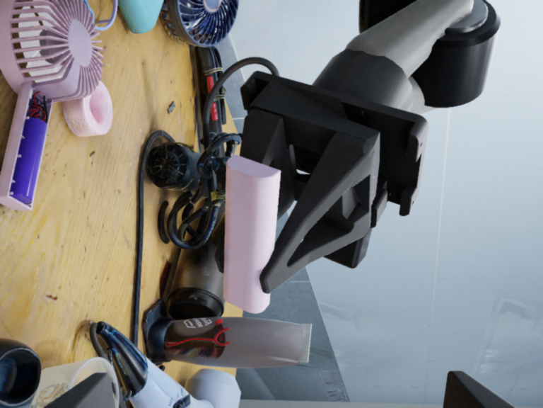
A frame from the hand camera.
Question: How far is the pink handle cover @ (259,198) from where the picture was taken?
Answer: Approximately 8.9 inches.

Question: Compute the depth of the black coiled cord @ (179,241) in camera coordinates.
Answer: Approximately 21.3 inches.

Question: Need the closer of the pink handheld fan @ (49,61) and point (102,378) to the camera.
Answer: Point (102,378).

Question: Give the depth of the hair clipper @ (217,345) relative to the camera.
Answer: Approximately 19.3 inches.

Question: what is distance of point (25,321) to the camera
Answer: Approximately 13.5 inches.

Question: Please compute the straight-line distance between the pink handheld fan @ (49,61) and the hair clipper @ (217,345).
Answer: Approximately 10.9 inches.

